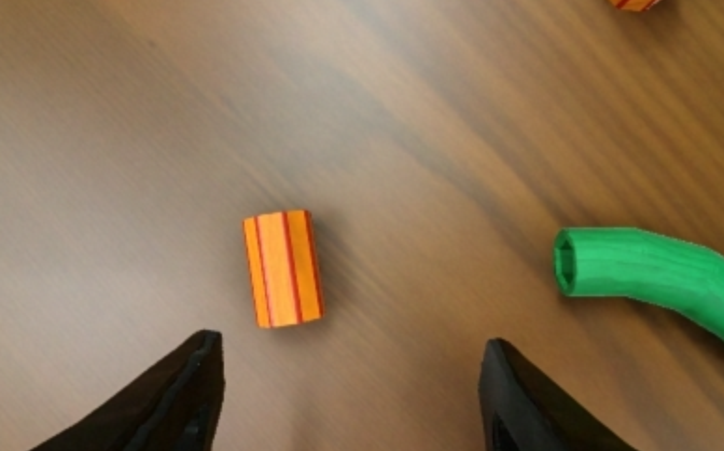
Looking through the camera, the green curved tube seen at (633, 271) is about 15 cm away.
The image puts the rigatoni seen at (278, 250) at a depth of 15 cm.
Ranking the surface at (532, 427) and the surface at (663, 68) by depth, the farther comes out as the surface at (663, 68).
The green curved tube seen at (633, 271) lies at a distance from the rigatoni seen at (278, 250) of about 10 cm.
